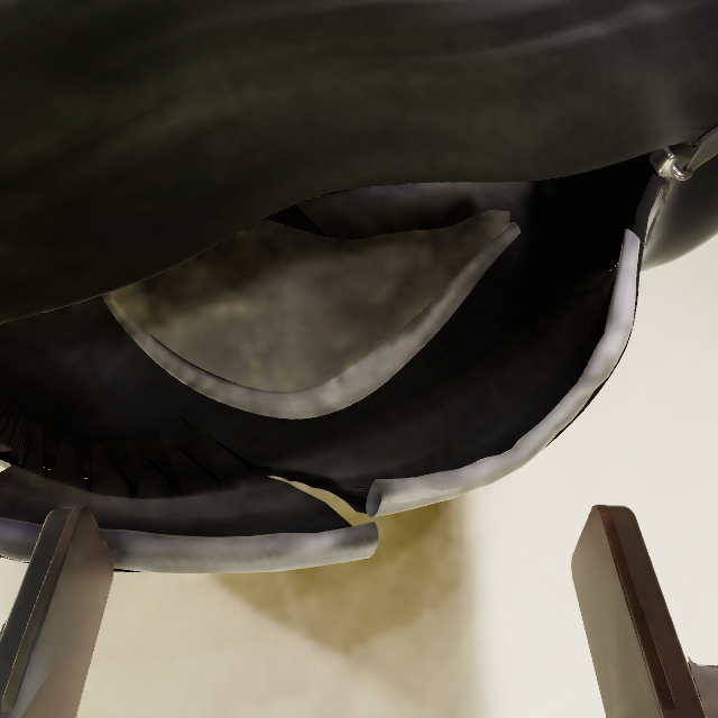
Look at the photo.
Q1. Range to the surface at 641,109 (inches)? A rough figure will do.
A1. 7in

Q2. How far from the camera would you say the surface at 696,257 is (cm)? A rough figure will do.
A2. 42cm

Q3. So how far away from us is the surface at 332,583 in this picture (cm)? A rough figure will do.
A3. 28cm

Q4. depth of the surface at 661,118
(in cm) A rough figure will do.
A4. 18cm

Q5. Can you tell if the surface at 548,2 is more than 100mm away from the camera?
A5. yes

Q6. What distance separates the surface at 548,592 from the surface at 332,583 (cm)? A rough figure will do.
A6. 10cm

